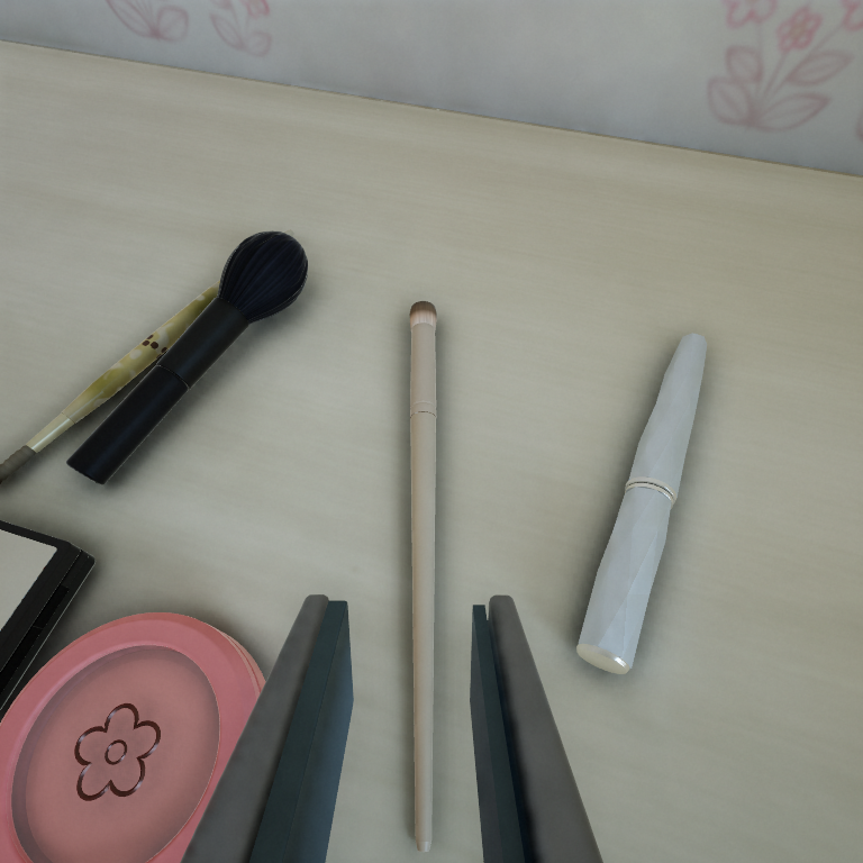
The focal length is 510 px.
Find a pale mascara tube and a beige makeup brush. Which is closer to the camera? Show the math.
Pale mascara tube: pixel (630, 579), depth ≈ 13.0 cm
Beige makeup brush: pixel (424, 365), depth ≈ 17.5 cm
Comparison: 13.0 < 17.5
Closer: pale mascara tube
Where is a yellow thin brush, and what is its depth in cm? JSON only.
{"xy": [134, 360], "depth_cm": 18.0}
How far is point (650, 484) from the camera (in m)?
0.145
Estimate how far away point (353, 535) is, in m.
0.152
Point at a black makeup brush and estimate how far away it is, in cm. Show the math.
Location: (257, 297)
Edge pixels: (72, 467), (298, 241)
Size in the image = √((298 - 72)² + (467 - 241)²) = 320 px
True size ≈ 10.4 cm
Depth = focal length · true size / size in the image = 510 · 10.4 / 320 = 16.6 cm
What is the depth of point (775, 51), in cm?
21.8
